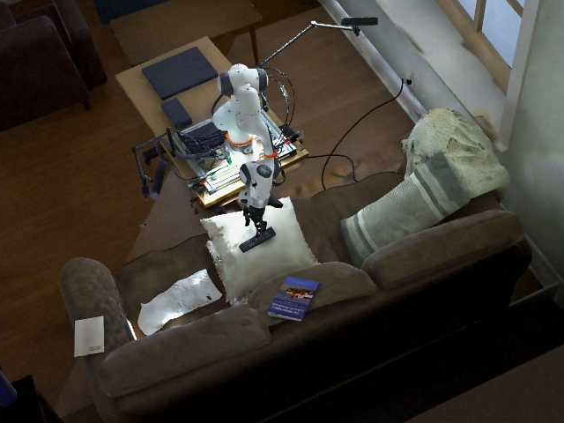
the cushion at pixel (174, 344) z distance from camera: 3.04 meters
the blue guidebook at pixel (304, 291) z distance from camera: 3.20 meters
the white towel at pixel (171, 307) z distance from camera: 3.63 meters
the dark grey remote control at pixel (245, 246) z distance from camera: 3.46 meters
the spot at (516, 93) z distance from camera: 3.66 meters
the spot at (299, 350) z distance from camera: 3.27 meters
